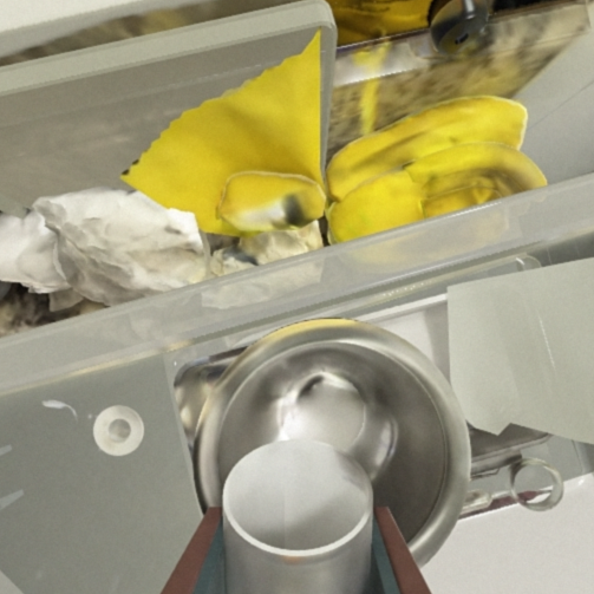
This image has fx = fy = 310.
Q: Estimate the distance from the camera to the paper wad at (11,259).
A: About 18.5 centimeters.
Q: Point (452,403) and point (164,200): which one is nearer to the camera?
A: Point (452,403).
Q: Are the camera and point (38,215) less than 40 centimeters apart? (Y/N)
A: Y.
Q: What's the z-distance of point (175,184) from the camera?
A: About 17.6 centimeters.
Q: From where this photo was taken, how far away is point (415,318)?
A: About 18.2 centimeters.
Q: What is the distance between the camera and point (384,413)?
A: About 16.6 centimeters.
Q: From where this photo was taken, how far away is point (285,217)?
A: About 17.5 centimeters.
